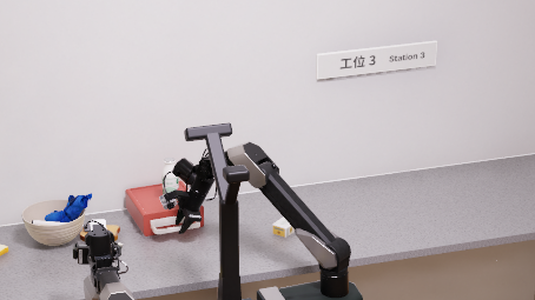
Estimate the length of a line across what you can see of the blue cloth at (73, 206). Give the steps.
Real size: about 13.8 cm
Edge pixels: (55, 222), (88, 194)
Size in pixels = sqrt((88 - 55)^2 + (222 - 194)^2) = 43 px
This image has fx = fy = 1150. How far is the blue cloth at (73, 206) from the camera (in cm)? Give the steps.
Distance = focal length * real size / size in pixels = 1150 * 13.8 / 43 = 369.1 cm
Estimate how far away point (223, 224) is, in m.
2.982
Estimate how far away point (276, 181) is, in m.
3.245
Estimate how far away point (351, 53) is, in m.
3.729
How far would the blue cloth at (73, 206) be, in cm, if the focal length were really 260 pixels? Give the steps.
Distance = focal length * real size / size in pixels = 260 * 13.8 / 43 = 83.4 cm
